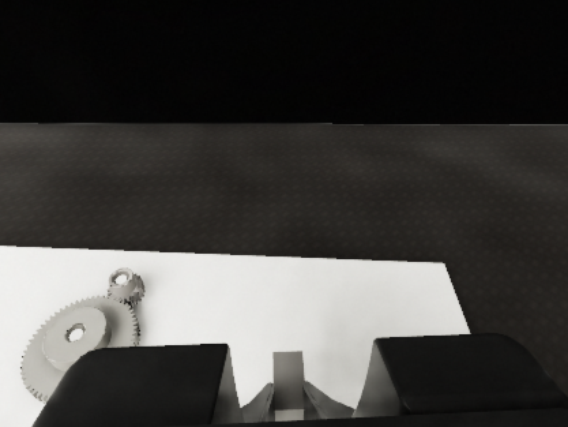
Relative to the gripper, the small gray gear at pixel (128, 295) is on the left.
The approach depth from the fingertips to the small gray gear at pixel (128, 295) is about 96 millimetres.
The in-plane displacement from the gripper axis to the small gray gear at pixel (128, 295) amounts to 102 millimetres left and 27 millimetres down.
